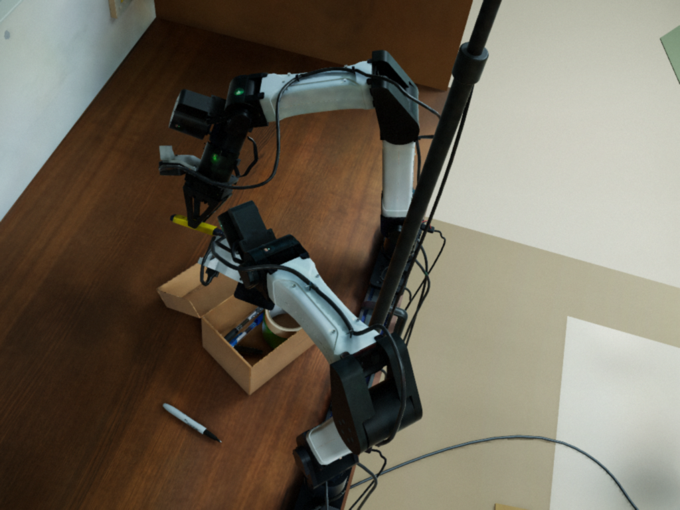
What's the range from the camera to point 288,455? roughly 1.26 m
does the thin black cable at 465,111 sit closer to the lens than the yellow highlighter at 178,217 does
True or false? true
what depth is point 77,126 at roughly 1.66 m
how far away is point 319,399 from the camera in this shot roughly 1.33 m
